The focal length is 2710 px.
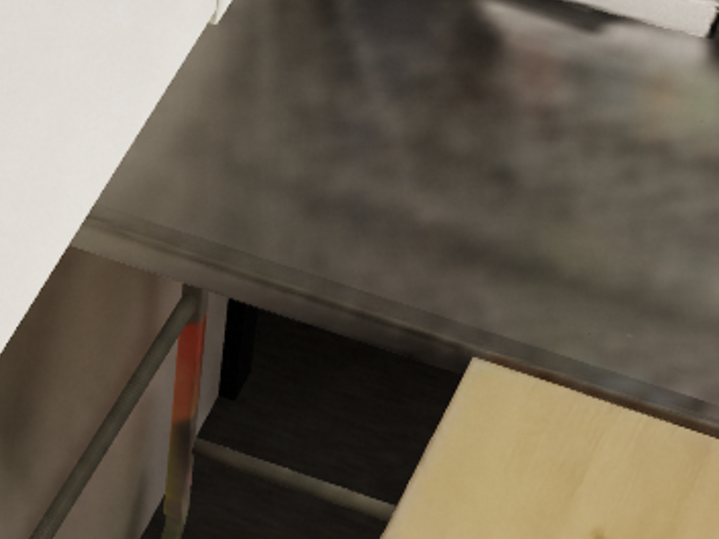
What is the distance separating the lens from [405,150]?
1732 millimetres

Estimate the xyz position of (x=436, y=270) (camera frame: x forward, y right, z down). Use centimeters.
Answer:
(165.0, 4.7, 0.1)

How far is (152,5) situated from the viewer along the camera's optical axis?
947mm

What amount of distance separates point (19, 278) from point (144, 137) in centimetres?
82.8

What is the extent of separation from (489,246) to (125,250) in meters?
0.224

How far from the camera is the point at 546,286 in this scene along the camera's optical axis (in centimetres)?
164.9

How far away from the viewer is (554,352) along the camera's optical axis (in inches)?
63.29

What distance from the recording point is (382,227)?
1.674 metres

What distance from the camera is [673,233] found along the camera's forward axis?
5.570 feet

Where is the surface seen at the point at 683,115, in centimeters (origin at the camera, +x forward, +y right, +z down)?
(178.7, 21.2, -10.1)

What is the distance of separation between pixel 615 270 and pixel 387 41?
25.3cm

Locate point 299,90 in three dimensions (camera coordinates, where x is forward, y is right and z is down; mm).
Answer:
(1765, -39, -116)

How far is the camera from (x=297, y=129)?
1.736 m

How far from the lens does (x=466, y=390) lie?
156.8 centimetres

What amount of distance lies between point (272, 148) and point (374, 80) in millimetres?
101

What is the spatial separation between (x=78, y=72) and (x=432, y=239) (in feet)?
2.623

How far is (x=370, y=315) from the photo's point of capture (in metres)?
1.617
